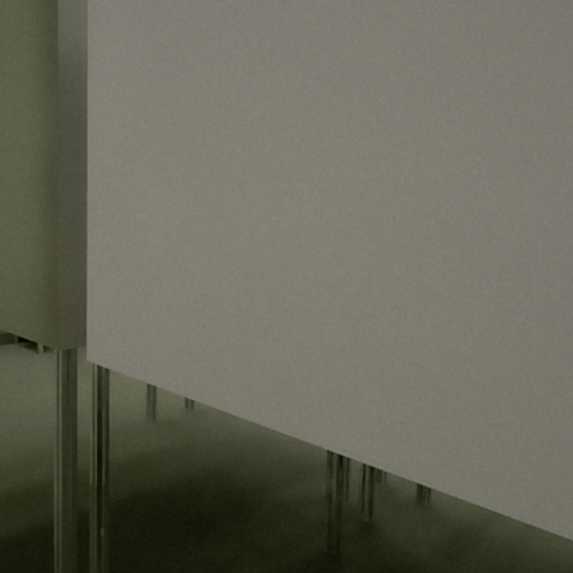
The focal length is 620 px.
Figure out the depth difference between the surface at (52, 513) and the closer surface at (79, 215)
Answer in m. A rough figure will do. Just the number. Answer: 0.7
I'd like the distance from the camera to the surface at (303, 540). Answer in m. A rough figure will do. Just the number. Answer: 2.0
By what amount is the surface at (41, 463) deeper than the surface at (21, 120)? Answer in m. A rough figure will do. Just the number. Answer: 1.0
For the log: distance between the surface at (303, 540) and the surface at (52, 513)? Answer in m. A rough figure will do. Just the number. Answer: 0.8
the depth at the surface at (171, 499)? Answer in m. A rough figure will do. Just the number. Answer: 2.2
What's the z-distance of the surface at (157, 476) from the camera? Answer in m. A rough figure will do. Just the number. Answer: 2.4
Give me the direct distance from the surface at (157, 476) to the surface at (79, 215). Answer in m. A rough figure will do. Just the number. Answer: 1.3
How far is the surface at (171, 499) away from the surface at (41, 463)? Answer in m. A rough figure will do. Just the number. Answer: 0.6
